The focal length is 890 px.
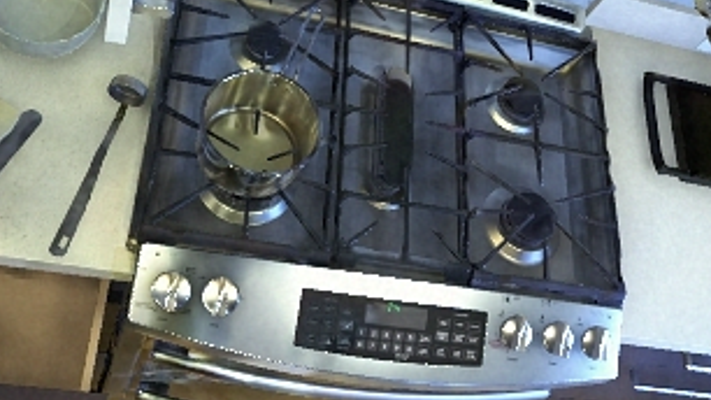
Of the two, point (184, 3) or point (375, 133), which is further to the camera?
point (375, 133)

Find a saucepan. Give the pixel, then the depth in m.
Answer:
(275, 89), 1.311 m

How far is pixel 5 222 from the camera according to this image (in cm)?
123.0

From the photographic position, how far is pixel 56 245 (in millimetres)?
1237

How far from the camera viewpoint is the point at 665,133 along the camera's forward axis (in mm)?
1662

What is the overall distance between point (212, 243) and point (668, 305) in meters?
0.78

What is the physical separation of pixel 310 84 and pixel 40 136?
1.451 ft

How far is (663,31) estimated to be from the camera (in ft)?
5.66

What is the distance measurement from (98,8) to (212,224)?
1.234 ft

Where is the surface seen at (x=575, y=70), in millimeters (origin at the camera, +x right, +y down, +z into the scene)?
(422, -248, 1666)

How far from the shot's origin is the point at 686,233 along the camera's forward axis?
1.58 metres

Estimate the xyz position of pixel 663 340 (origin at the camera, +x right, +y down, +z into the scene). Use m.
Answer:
(0.513, 0.232, 1.475)

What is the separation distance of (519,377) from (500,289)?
136mm

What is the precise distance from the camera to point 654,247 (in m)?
1.55

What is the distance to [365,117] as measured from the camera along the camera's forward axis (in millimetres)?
1503

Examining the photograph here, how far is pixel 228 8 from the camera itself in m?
1.51
